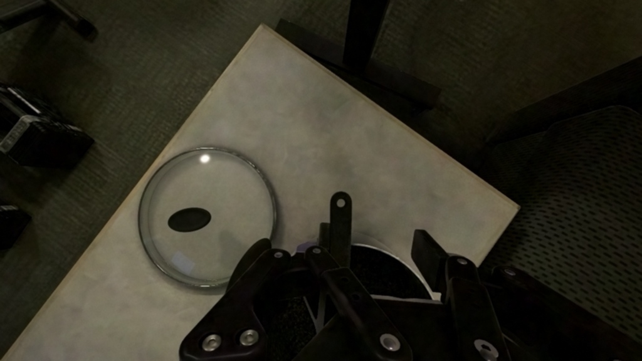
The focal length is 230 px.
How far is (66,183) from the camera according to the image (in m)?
0.87

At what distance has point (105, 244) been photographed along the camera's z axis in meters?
0.40

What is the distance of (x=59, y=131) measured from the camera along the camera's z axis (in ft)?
2.48

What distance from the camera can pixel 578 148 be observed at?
1.444 ft

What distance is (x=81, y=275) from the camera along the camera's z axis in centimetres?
40.1

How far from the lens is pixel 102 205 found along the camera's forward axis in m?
0.86

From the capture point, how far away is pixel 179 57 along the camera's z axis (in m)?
0.88

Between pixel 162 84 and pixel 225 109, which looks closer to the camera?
pixel 225 109

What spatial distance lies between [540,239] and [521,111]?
0.50 meters

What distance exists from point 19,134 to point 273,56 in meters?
0.90

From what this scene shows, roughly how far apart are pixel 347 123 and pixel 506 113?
30.71 inches

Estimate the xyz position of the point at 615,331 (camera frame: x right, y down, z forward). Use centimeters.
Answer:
(9.7, 5.0, 7.6)

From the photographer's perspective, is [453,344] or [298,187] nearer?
[453,344]

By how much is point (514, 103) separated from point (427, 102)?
0.36 meters

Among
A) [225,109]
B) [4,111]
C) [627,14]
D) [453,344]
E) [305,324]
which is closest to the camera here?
[453,344]

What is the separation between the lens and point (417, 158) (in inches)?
15.65

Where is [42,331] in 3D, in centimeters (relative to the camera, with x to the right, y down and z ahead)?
(-48.2, 26.1, 39.8)
